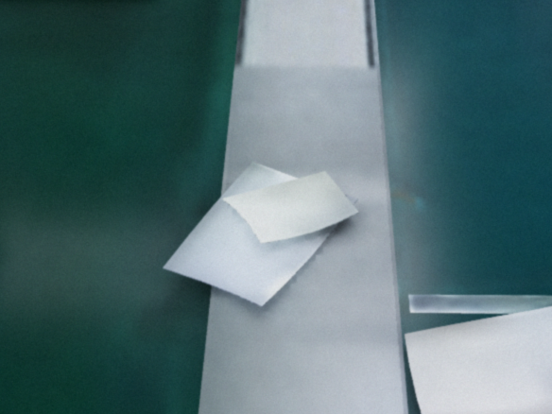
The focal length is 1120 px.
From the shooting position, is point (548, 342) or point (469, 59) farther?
point (469, 59)

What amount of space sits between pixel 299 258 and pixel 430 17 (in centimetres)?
12.3

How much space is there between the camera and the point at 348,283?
25.9 centimetres

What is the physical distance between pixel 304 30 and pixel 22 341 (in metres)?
0.14

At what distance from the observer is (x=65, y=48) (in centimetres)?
35.5

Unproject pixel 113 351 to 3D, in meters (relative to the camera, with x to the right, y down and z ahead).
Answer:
(-0.037, 0.033, 0.255)

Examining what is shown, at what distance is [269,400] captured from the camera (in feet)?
0.76

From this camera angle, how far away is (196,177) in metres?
0.30

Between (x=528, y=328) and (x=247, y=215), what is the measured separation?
0.07 metres

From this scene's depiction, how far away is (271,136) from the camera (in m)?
0.30

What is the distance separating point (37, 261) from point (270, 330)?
68 millimetres

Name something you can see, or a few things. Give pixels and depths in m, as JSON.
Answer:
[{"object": "white paper scrap", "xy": [212, 260], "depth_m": 0.262}]

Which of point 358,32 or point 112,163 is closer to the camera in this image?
point 112,163

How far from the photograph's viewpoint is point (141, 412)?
0.790ft

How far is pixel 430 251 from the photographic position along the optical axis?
26.8cm

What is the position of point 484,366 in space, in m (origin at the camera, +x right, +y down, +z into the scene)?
(0.044, 0.034, 0.237)

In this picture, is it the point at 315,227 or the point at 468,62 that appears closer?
the point at 315,227

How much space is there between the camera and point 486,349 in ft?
0.79
